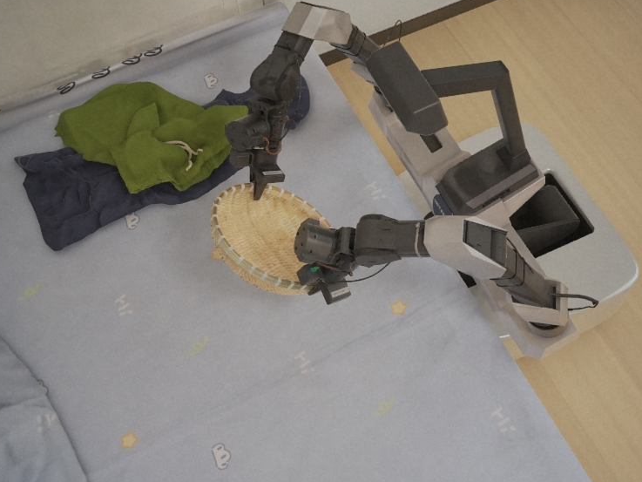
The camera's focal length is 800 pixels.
How much extra distance from the camera does the spot at [546, 247] have compared with the spot at [273, 83]? Use metres. Number only.
0.74
How much extra distance from the camera does the spot at [112, 140] have compared with the spot at [385, 238]? Use metres. Number only.
0.70
How much extra distance from the camera does the green garment at [131, 116] have compared with the spot at [556, 329]? Use metres. Number only.
0.44
What's the distance from my viewpoint to the spot at [332, 430]? Use metres. Number only.
1.63
Where along the depth axis is the spot at [164, 363], counting from the camera? Use metres. Number only.
1.72
Estimate the distance that separates the spot at [273, 83] and the green garment at [131, 116]. Use metres. Number only.
0.69
